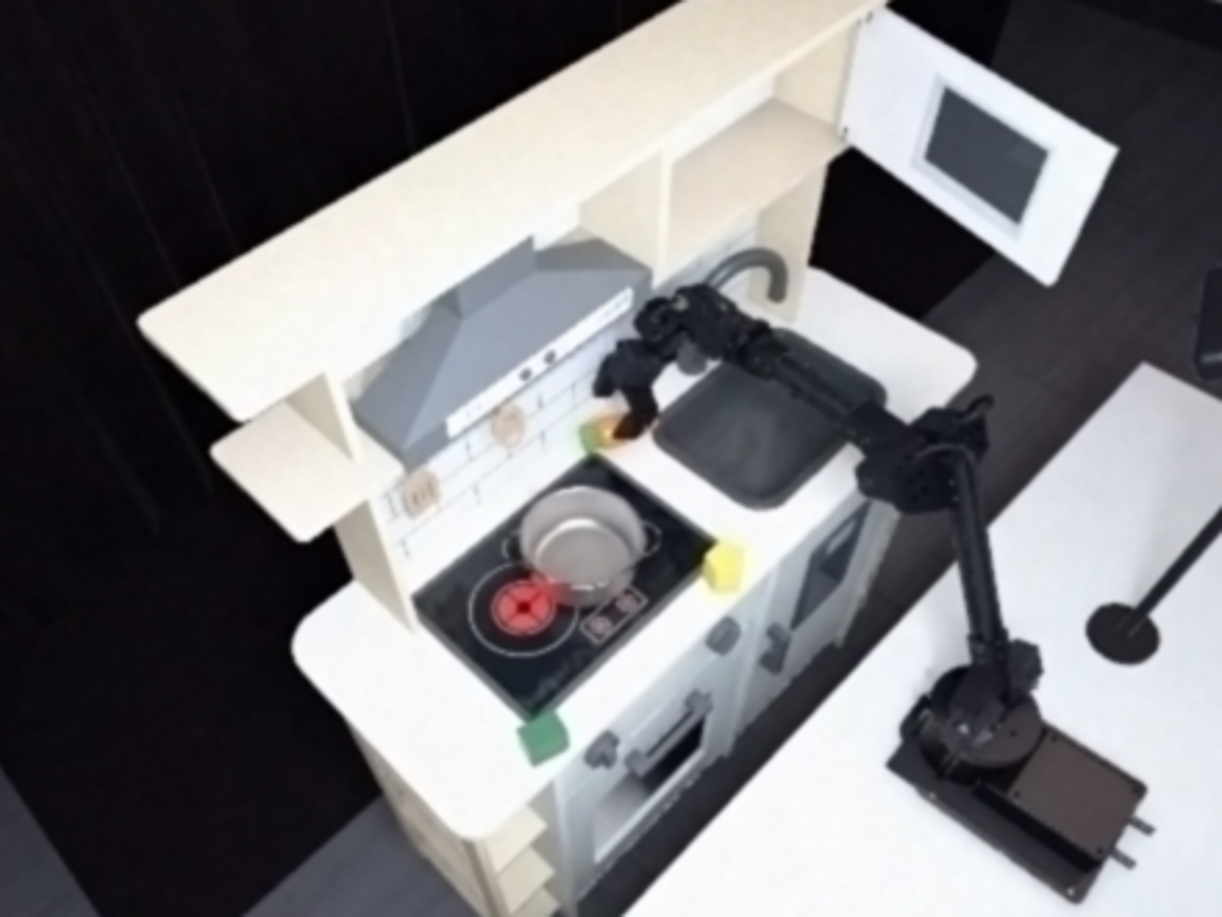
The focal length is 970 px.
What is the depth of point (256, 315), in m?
0.636
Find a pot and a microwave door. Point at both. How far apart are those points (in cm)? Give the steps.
Pot: pixel (592, 568), depth: about 98.2 cm
Microwave door: pixel (1006, 148), depth: about 78.3 cm
Gap in the image plane: about 47.2 cm
Depth gap = 98.2 - 78.3 = 19.9 cm
Total distance = sqrt(gap in the image plane^2 + depth gap^2) = sqrt(47.2^2 + 19.9^2) = 51.2 cm
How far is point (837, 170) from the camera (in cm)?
223.2
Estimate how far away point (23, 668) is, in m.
1.586
